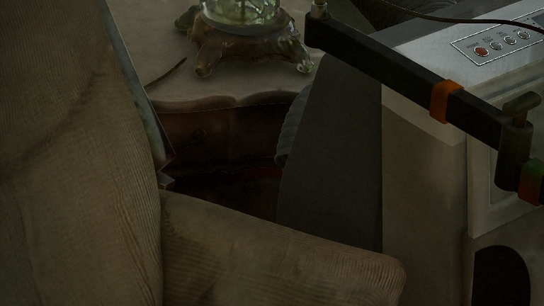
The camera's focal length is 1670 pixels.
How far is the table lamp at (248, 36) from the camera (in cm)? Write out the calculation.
Real size ~ 16.9 cm
Edge pixels: (187, 39), (300, 34)
Apparent size = sqrt((300 - 187)**2 + (39 - 34)**2) = 113 px
Distance = focal length * real size / apparent size = 1670 * 16.9 / 113 = 249.8 cm
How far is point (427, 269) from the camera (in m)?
1.98
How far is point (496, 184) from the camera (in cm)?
133.5
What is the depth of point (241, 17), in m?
2.40
